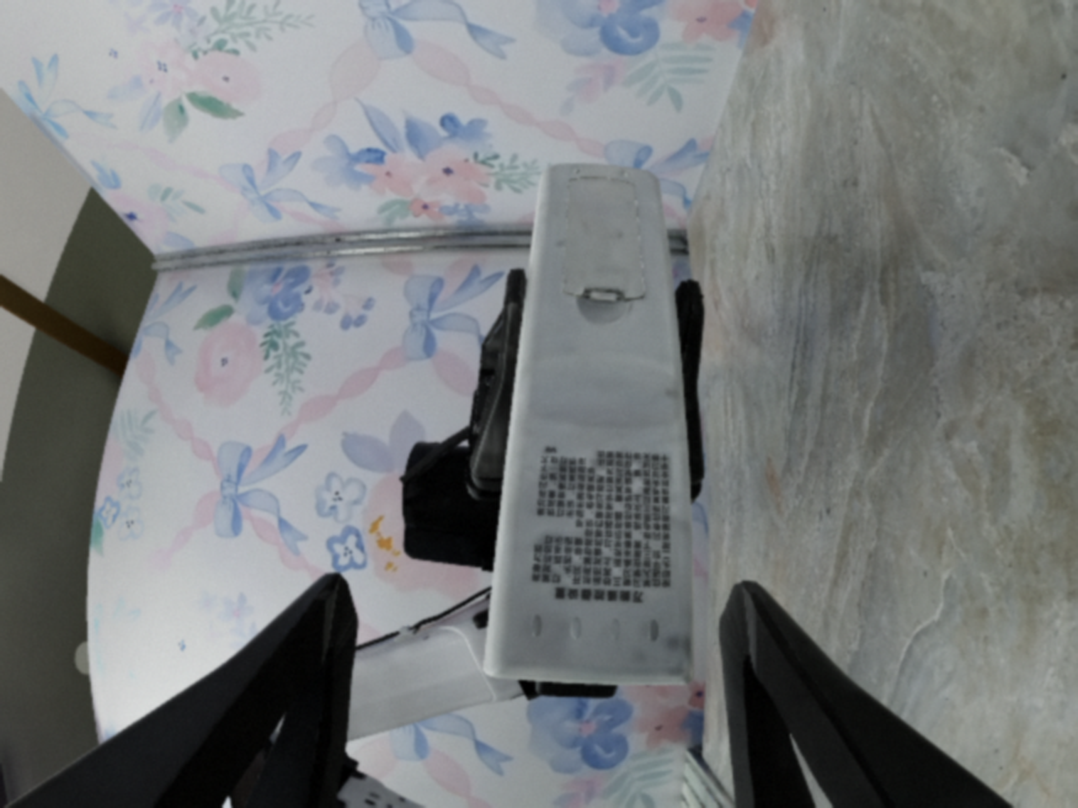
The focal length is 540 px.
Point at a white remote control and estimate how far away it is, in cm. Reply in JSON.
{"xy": [615, 621], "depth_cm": 11.1}
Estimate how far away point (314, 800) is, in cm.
7.2
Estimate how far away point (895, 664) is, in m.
0.213
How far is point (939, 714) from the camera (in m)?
0.168
